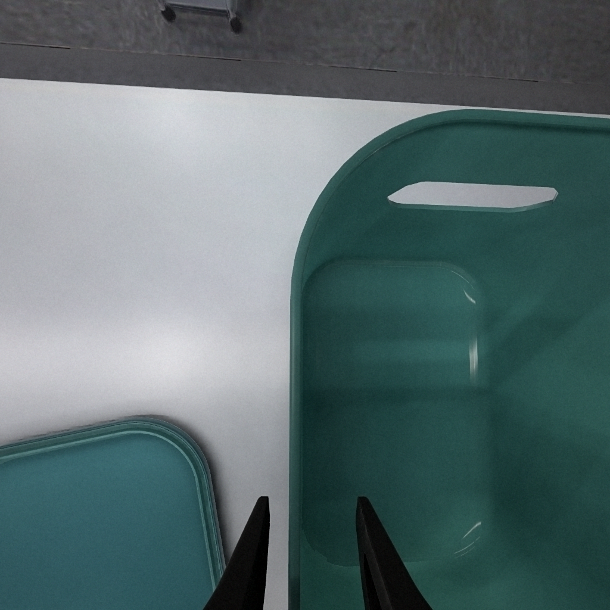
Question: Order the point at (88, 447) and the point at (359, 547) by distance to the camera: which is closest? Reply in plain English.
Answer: Looking at the point at (88, 447) and the point at (359, 547), what sits nearer the lens is the point at (359, 547).

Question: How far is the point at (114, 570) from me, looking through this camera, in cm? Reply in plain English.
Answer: Along the camera's viewing axis, the point at (114, 570) is 20.2 centimeters out.

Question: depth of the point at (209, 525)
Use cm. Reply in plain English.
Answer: The point at (209, 525) lies at roughly 20.5 centimeters from the camera.

